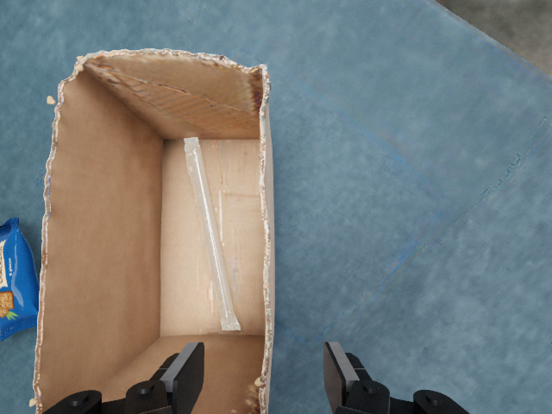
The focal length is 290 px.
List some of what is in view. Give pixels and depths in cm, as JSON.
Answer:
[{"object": "plastic tube", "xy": [227, 322], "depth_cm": 30.7}]

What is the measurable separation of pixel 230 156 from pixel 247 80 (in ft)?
0.474

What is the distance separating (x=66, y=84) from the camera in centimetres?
18.4

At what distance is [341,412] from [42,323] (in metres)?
0.183

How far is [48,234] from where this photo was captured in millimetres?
175

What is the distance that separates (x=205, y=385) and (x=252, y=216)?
0.165 metres

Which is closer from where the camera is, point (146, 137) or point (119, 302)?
point (119, 302)

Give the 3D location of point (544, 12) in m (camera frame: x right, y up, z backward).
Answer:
(1.051, 0.761, -1.123)

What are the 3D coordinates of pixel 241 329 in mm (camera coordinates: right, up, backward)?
(-38, -135, -315)

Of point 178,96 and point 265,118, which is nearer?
point 265,118

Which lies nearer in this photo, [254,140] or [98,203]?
[98,203]

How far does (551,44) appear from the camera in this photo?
3.656 ft

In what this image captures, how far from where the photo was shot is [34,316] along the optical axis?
0.976ft

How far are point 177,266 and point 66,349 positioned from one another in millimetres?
138

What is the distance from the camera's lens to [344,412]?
0.076 meters

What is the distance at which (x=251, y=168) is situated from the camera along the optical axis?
325 mm

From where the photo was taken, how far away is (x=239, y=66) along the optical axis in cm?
17.6

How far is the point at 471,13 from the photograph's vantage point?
1.128m
